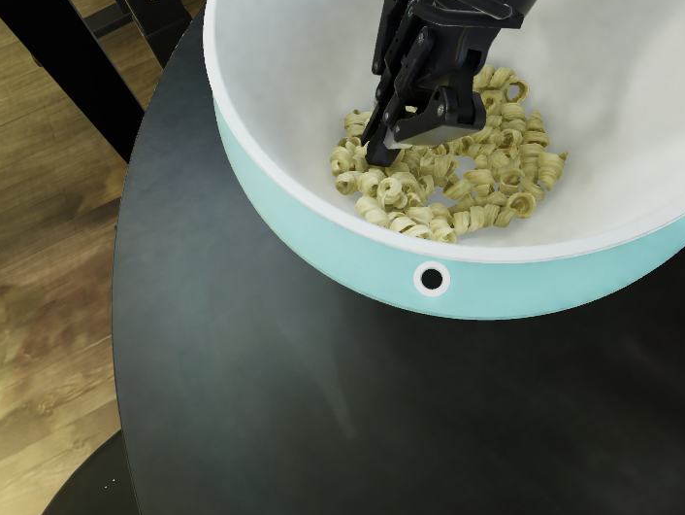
<question>How far off is the spot at pixel (x=428, y=335) from whoever took this picture? Use millimeters. Digits only.</question>
<answer>340</answer>
<question>Which of the spot at pixel (x=146, y=196) or the spot at pixel (x=53, y=100) is the shorter distance from the camera?</question>
<answer>spot at pixel (x=146, y=196)</answer>
<question>Tell me which of the spot at pixel (x=45, y=36) and the spot at pixel (x=283, y=33) is more distant from the lens.</question>
<answer>spot at pixel (x=45, y=36)</answer>
<question>Estimate how far from the lens the spot at pixel (x=538, y=265) is. Use millimeters. Digits only.</question>
<answer>189</answer>
<question>I want to know how far the spot at pixel (x=45, y=36) is from the spot at pixel (x=283, y=33). Use millimeters. Digits only.</question>
<answer>450</answer>
<question>How much distance separates the camera from the spot at pixel (x=478, y=441)? Use millimeters. Digits only.</question>
<answer>313</answer>
